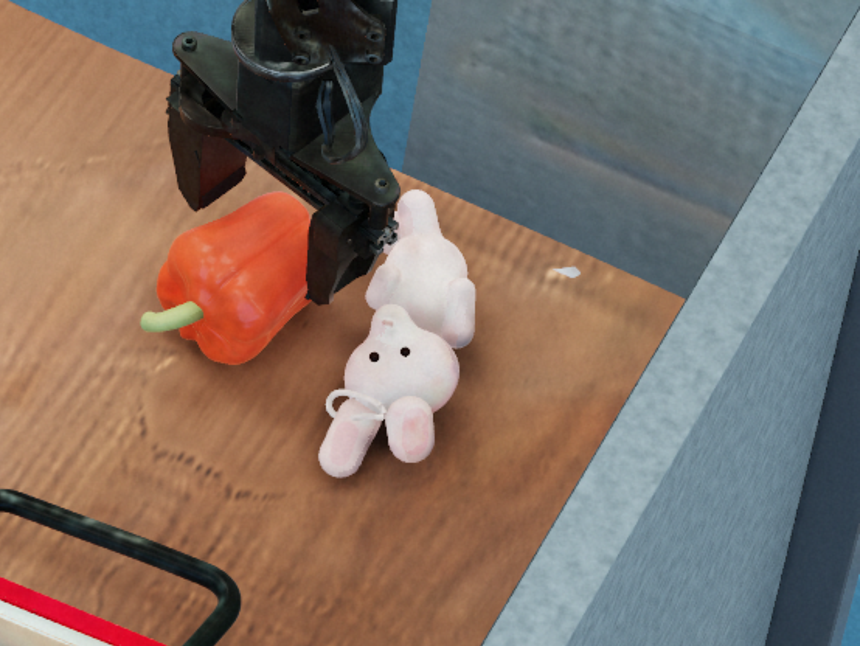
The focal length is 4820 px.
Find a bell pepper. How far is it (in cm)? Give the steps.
Pixel: (233, 253)
Edges: (205, 355), (275, 192)
Apparent size = √((275 − 205)² + (355 − 192)²) = 177 px
Real size ≈ 6.3 cm
Distance from the camera = focal length × real size / apparent size = 4820 × 6.3 / 177 = 171.6 cm
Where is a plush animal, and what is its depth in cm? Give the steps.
Pixel: (391, 388)
Edges: (369, 330), (457, 362)
Apparent size = √((457 − 369)² + (362 − 330)²) = 94 px
Real size ≈ 3.3 cm
Distance from the camera = focal length × real size / apparent size = 4820 × 3.3 / 94 = 169.2 cm
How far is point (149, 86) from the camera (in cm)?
179.1
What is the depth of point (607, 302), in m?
1.740
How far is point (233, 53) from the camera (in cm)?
166.9
